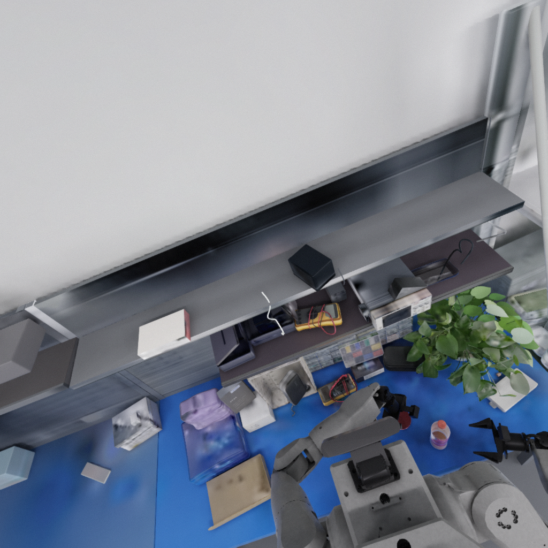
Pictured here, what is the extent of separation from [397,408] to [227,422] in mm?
764

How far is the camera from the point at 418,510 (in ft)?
2.10

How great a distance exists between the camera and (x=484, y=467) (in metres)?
0.72

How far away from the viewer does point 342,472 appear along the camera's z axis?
721mm

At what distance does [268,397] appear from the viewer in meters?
1.54

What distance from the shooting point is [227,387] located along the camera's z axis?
1421mm

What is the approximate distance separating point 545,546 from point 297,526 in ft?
1.69

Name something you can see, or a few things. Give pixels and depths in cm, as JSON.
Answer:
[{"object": "multimeter", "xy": [314, 317], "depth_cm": 124.0}, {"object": "brown cardboard box", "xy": [241, 485], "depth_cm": 135.2}, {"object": "blue package", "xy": [221, 439], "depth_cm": 145.1}, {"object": "green plant", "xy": [483, 341], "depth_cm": 128.4}]

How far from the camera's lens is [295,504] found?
0.85 meters

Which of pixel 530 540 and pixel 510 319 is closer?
pixel 530 540

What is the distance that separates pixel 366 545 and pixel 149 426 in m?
1.35

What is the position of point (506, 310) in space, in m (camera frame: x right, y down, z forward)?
(0.951, 0.150, 1.302)

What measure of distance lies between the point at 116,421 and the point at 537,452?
1.82 meters

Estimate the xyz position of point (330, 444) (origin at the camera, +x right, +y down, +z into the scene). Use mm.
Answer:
(122, 366, 681)

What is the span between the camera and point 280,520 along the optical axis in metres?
0.82

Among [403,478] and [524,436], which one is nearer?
[403,478]

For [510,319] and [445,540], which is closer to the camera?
[445,540]

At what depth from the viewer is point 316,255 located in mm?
1094
